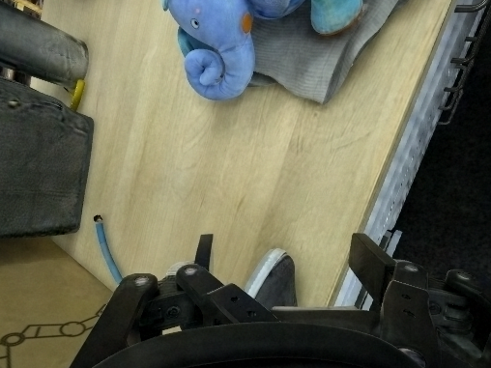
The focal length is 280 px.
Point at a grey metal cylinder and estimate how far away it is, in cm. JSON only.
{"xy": [42, 58], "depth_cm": 50.3}
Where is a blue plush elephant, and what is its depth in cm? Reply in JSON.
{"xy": [207, 3], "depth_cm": 26.1}
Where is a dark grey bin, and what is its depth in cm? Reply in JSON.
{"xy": [21, 145], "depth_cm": 46.4}
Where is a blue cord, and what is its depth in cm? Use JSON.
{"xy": [105, 247], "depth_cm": 51.9}
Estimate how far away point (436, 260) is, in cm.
97.9
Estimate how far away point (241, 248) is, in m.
0.376
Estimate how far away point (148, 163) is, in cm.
47.2
